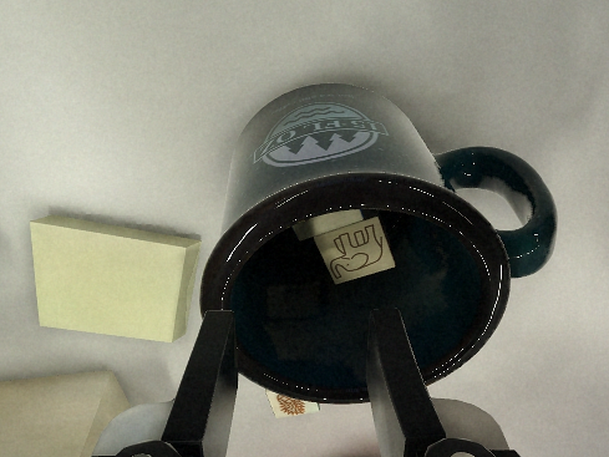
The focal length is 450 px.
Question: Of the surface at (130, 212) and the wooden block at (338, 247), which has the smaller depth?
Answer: The wooden block at (338, 247).

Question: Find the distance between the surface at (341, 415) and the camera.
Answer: 35.1 centimetres.

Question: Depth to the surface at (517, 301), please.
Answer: 28.7 centimetres.

